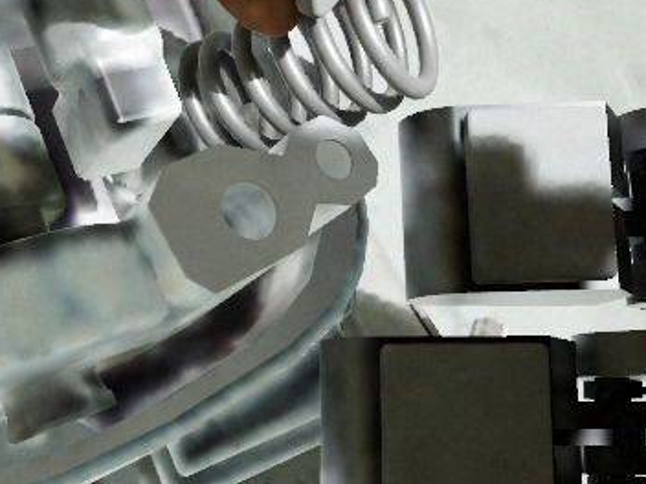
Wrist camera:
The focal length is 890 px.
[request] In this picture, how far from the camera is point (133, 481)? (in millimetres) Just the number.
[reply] 185
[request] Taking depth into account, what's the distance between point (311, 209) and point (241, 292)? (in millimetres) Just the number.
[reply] 46
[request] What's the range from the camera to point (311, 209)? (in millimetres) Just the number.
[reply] 121
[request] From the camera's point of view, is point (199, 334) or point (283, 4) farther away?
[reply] point (199, 334)
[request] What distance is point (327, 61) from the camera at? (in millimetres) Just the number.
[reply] 129
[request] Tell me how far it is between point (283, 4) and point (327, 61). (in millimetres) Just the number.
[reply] 13
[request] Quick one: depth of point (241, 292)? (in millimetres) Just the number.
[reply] 163
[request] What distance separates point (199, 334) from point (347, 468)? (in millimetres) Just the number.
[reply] 44
